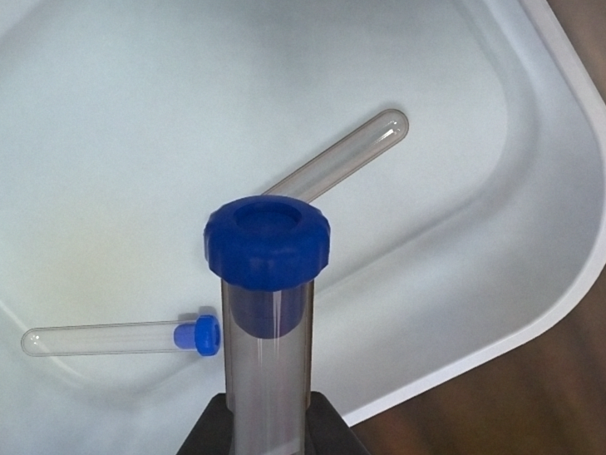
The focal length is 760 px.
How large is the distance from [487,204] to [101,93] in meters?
0.135

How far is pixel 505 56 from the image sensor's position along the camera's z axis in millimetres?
232

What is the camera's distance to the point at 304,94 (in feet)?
0.809

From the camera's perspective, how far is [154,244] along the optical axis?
0.919 feet

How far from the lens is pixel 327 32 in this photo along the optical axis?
236 mm

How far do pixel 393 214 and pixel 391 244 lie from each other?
0.012 metres

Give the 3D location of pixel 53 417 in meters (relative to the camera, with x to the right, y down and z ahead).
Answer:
(-0.100, 0.076, 0.300)

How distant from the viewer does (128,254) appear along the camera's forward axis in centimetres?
28.4

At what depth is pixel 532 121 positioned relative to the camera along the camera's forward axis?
0.238 m

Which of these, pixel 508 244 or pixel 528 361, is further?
pixel 528 361

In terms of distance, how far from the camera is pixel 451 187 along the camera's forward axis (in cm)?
25.6

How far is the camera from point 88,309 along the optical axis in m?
0.298

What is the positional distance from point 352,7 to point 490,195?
77 mm

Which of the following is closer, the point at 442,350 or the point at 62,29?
the point at 442,350

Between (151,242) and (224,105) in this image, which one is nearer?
(224,105)

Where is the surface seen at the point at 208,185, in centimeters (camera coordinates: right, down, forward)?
(-3.3, -1.5, 26.6)

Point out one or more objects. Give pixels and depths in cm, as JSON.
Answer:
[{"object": "blue capped test tube", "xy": [150, 339], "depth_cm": 28.6}]

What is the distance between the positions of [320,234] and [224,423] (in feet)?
0.095
